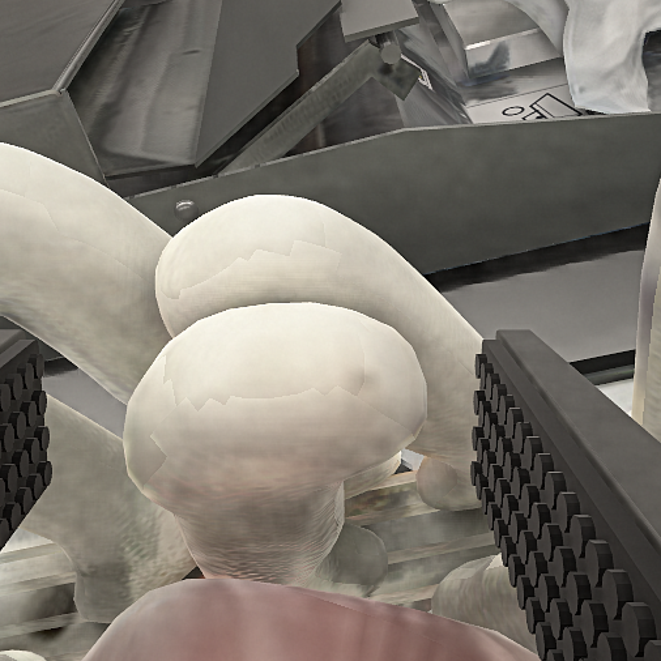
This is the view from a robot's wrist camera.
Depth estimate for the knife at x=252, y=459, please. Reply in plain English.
The range from the camera to the knife at x=252, y=459 is 10.5 cm.
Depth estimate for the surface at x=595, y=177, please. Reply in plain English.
The range from the camera to the surface at x=595, y=177 is 26.5 cm.
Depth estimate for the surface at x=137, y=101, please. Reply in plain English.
The range from the camera to the surface at x=137, y=101 is 30.6 cm.
